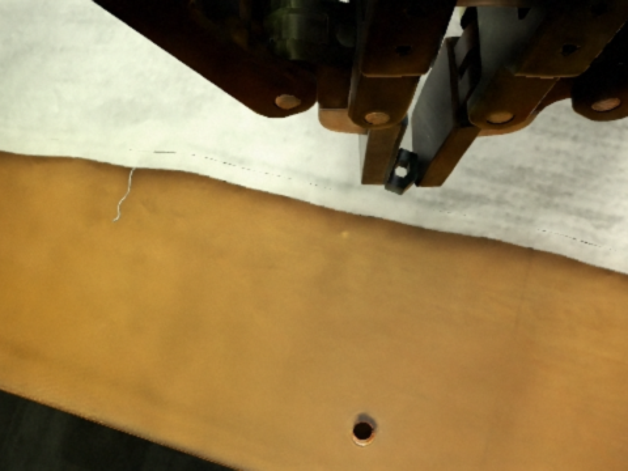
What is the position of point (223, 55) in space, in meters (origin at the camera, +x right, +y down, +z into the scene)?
(-0.015, -0.030, 0.106)

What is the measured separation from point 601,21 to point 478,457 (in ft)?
0.53

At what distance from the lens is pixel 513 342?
22.2 cm

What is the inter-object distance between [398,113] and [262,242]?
0.12m

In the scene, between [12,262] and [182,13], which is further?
[12,262]

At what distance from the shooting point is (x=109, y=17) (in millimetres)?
260

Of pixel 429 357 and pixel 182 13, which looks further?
pixel 429 357

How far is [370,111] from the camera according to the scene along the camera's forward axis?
12.5cm

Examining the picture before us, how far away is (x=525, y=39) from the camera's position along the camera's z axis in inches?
3.95

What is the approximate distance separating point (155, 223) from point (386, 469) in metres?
0.12

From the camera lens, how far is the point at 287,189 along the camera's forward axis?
0.24m

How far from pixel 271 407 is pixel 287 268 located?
0.05 meters

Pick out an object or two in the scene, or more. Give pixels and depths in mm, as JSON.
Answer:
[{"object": "nut", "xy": [407, 156], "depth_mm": 169}]

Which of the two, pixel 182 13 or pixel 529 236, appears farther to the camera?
pixel 529 236

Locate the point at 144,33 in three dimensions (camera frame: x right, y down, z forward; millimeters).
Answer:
(-27, -32, 100)

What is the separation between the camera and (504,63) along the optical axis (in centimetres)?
11.0

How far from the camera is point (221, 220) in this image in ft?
0.79

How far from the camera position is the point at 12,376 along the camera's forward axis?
23.3 cm
